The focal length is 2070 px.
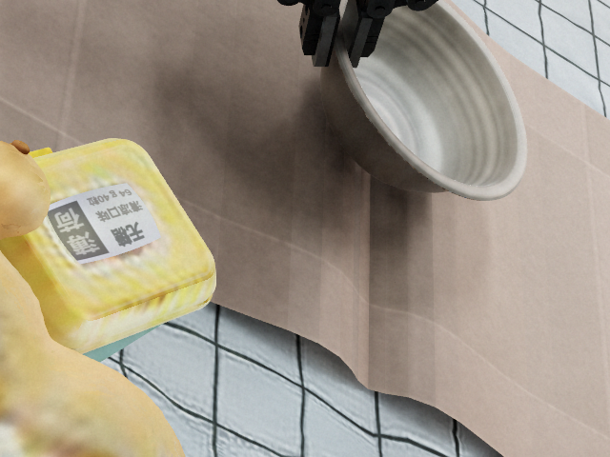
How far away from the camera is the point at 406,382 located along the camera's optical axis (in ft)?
3.153

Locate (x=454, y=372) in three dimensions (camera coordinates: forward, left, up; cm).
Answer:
(98.6, -7.1, -6.9)

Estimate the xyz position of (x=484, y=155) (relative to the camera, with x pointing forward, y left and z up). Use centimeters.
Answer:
(104.5, -9.0, 3.7)

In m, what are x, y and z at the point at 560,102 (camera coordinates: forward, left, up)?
(1.212, -0.149, 0.074)

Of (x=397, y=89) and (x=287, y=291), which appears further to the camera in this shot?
(x=397, y=89)

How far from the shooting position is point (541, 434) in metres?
1.021

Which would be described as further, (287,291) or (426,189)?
(426,189)

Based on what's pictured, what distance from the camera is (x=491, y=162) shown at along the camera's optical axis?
1038mm

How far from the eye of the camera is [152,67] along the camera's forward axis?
0.974 m

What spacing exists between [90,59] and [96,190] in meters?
0.231

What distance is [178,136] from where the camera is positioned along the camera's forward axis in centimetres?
96.0

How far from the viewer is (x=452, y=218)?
41.53 inches

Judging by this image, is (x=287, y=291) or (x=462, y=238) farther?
(x=462, y=238)

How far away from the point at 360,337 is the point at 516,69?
287 millimetres

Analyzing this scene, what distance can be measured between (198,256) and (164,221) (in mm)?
18

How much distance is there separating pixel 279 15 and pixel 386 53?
0.058 meters

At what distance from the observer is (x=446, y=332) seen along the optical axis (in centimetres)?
99.8

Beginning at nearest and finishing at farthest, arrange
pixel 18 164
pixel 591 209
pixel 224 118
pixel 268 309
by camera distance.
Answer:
1. pixel 18 164
2. pixel 268 309
3. pixel 224 118
4. pixel 591 209

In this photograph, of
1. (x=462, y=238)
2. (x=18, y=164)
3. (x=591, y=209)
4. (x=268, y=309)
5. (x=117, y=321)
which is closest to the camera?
(x=18, y=164)

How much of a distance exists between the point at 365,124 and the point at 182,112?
86 millimetres

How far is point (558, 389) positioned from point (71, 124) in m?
0.298

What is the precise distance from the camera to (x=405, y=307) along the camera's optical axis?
99.2 cm

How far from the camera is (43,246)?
2.283ft
